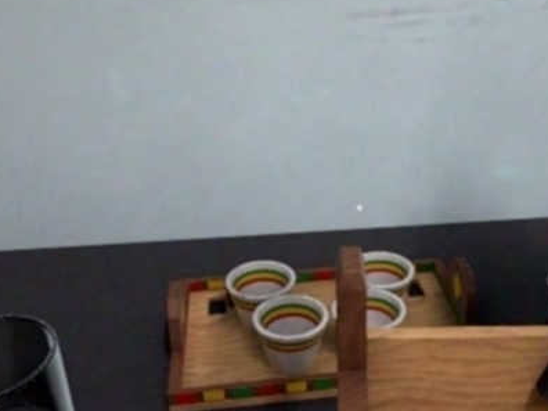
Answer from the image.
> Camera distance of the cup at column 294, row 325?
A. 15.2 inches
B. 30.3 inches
A
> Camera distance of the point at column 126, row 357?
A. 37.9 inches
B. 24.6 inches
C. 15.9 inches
C
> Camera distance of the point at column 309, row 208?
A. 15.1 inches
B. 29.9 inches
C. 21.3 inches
C
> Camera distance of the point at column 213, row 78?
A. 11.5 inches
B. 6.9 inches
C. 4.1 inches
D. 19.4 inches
D
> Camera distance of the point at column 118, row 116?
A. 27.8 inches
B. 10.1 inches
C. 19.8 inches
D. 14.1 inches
C
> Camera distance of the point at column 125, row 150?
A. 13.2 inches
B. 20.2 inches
B
